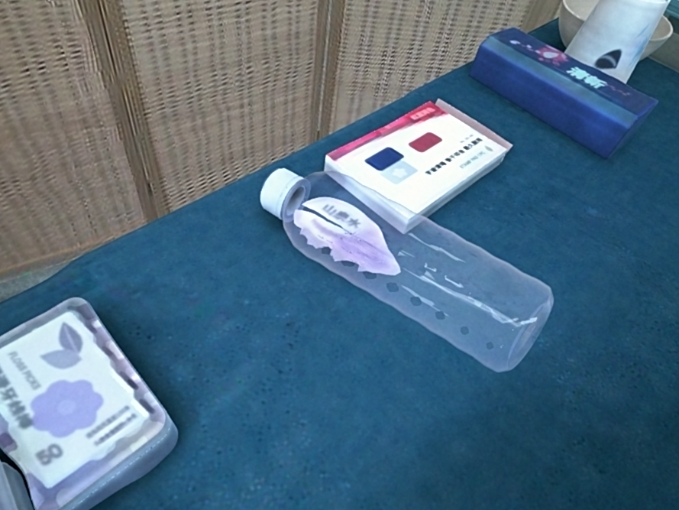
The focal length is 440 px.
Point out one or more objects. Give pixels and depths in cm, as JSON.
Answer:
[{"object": "clear plastic bottle", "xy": [486, 306], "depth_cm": 23.0}, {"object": "small rectangular package", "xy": [87, 388], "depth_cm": 19.4}, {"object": "dark blue patterned box", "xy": [589, 110], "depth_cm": 40.9}]

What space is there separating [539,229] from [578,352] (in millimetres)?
105

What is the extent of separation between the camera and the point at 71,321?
0.697ft

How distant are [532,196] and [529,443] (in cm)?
20.6

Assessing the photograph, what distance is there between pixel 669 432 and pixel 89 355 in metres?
0.31

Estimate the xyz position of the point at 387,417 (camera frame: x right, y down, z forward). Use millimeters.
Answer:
(25, 87, 236)

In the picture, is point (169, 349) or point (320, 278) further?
point (320, 278)

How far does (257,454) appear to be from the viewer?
0.21 m

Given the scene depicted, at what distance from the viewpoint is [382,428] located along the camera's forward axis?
0.23m

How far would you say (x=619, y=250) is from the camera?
34.4cm

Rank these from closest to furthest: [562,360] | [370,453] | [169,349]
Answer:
[370,453]
[169,349]
[562,360]

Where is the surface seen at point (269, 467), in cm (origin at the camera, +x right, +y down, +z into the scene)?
(-3.4, 10.4, 21.2)

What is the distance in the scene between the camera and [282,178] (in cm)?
28.2

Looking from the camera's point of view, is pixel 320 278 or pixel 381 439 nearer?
pixel 381 439

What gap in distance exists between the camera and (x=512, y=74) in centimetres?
44.8

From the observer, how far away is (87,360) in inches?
7.95

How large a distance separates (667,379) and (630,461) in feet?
0.22

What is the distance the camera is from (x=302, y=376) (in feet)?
0.80
